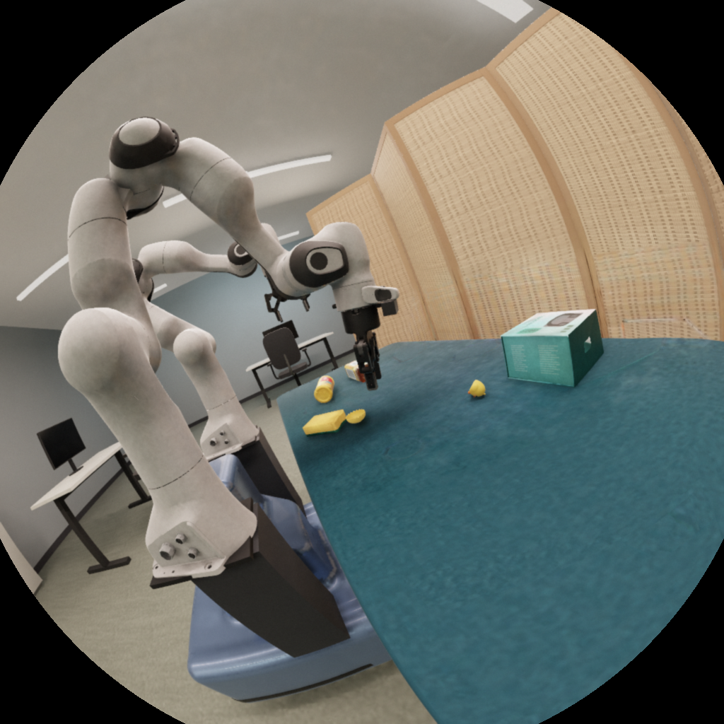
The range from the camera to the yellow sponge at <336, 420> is six hundred forty-two millimetres.
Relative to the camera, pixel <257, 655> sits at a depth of three hundred forty-seven millimetres.
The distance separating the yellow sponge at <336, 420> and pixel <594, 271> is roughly nine hundred fifteen millimetres.
